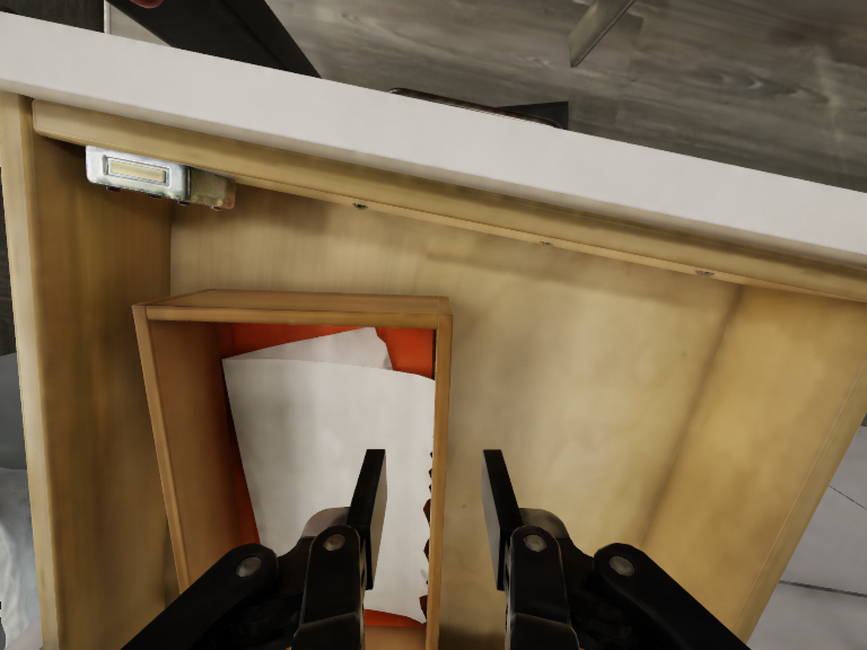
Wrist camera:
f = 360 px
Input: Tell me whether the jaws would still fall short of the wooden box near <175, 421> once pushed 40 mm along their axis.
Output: Yes.
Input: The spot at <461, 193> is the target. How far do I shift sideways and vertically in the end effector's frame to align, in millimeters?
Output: 10 mm right; 102 mm up.
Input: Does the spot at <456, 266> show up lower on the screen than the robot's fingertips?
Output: No.
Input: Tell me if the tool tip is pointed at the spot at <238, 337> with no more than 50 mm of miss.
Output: No.
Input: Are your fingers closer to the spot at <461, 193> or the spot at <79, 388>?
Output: The spot at <461, 193>.
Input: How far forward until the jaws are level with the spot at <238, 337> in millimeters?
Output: ~99 mm.
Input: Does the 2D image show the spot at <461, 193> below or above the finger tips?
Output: Above.
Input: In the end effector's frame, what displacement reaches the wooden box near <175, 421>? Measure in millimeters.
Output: 139 mm left; 11 mm down; 56 mm forward.
